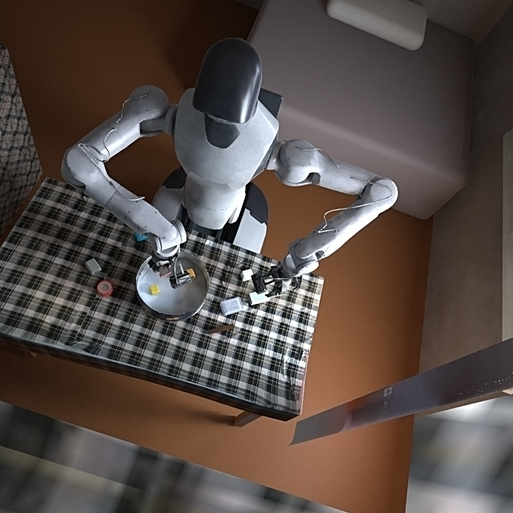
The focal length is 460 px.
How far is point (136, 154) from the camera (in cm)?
285.3
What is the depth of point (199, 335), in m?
1.67
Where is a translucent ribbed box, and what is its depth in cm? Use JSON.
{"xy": [226, 309], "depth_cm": 171.4}
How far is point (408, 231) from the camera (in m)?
3.10
